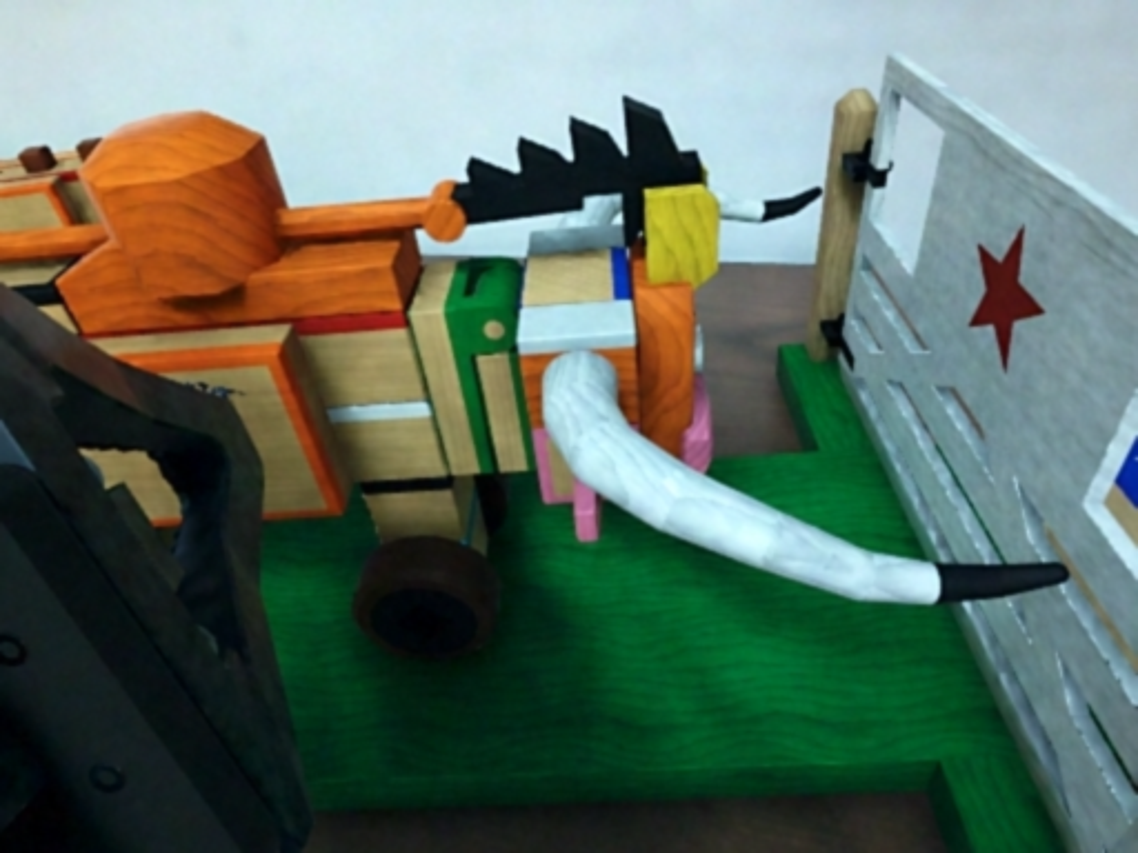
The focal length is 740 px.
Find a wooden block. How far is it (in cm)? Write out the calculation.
Position in the image: (576, 272)
Edge pixels: (522, 280), (628, 274)
Apparent span = sqrt((628 - 522)^2 + (280 - 274)^2) = 106 px
Real span ≈ 3.1 cm
Distance = focal length * real span / apparent span = 740 * 3.1 / 106 = 21.6 cm
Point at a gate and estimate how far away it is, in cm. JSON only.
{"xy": [1043, 247], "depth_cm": 19.2}
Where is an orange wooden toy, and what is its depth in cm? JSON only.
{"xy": [256, 263], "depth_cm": 20.2}
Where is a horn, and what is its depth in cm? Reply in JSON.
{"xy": [587, 389], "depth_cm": 17.8}
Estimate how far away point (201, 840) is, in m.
0.07
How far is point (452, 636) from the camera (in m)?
0.27
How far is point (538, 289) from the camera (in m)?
0.21
